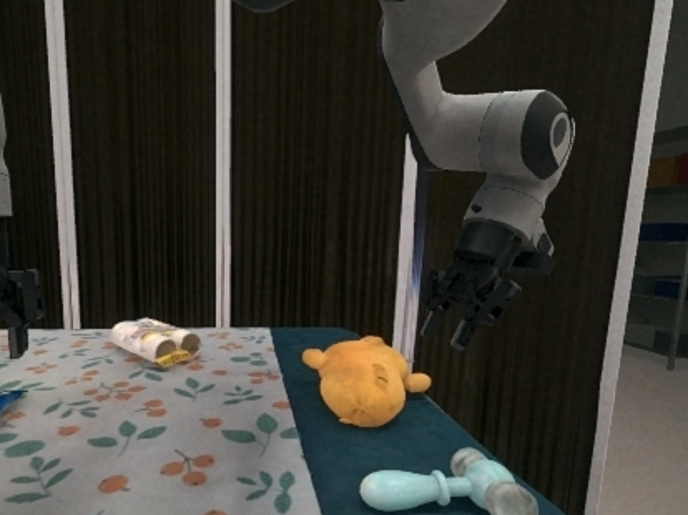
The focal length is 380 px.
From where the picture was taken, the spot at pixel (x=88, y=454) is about thirty-two centimetres away.
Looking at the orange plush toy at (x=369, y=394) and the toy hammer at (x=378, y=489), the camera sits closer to the toy hammer.
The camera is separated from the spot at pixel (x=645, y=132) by one hundred four centimetres.
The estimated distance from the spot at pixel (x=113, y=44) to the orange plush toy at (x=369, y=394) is one hundred twenty-two centimetres.
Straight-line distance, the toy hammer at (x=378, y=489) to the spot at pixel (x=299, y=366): thirty-five centimetres.
